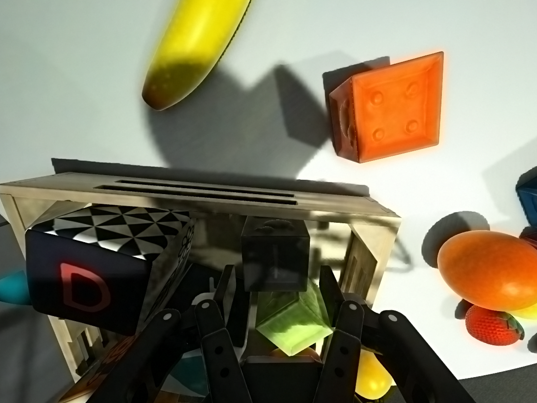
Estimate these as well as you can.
Relative to where the gripper currently aims, the spot at <220, 186> lies 0.056 m left and 0.060 m up.
Relative to where the gripper currently aims, the spot at <337, 22> lies 0.047 m right and 0.189 m up.
Depth-wise, along the approach, the spot at <328, 259> lies in front of the fingers by 0.053 m.
